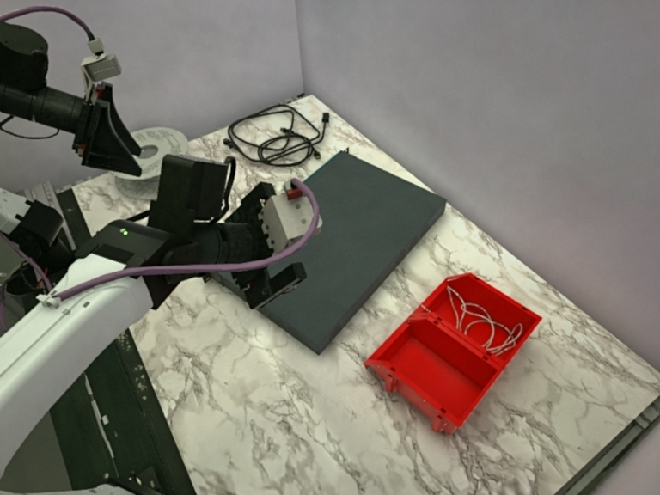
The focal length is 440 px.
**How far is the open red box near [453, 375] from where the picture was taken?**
Maybe 74.7 centimeters.

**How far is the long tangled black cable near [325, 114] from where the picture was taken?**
Maybe 124.3 centimeters.

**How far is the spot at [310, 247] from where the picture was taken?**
Maybe 88.9 centimeters.

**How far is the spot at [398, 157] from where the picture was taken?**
Maybe 110.0 centimeters.

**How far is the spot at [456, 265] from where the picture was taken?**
Maybe 90.0 centimeters.

